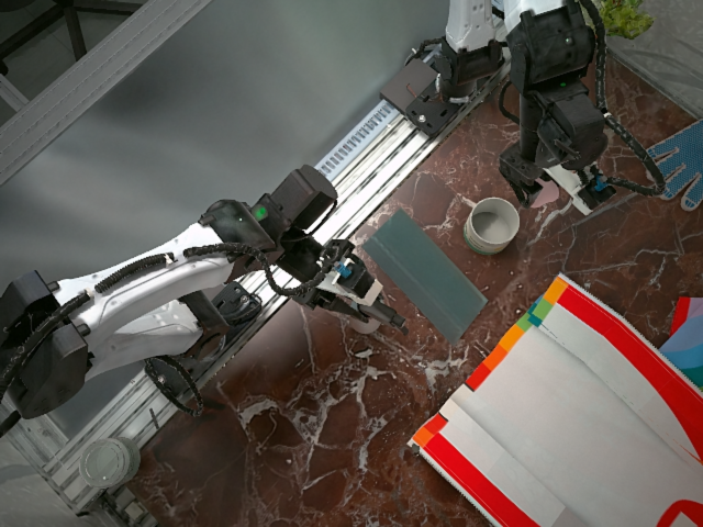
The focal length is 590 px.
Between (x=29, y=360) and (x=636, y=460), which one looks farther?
(x=636, y=460)

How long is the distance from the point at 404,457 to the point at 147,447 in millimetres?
400

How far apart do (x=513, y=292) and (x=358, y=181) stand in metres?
0.322

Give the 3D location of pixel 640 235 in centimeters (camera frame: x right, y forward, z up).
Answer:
(48.5, 98.5, 4.7)

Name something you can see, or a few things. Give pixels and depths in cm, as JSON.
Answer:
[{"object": "dark rectangular board", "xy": [433, 280], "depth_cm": 97.0}, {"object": "clear jar", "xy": [131, 447], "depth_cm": 88.9}]

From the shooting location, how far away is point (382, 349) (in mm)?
947

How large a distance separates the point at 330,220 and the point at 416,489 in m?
0.455

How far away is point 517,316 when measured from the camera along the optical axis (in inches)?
37.61

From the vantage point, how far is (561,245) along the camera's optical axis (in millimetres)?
984

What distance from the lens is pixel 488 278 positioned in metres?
0.973

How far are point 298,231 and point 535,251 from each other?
1.443ft

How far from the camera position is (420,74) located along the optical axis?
41.47 inches

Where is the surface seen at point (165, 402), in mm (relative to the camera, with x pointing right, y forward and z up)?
(-295, 933, -221)

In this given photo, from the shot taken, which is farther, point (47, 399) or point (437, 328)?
point (437, 328)

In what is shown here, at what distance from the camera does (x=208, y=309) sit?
0.813 m

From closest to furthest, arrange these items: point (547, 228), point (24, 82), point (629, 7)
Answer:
point (629, 7) < point (547, 228) < point (24, 82)

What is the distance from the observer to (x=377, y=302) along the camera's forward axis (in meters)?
0.770

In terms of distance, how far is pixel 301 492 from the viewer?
895 mm
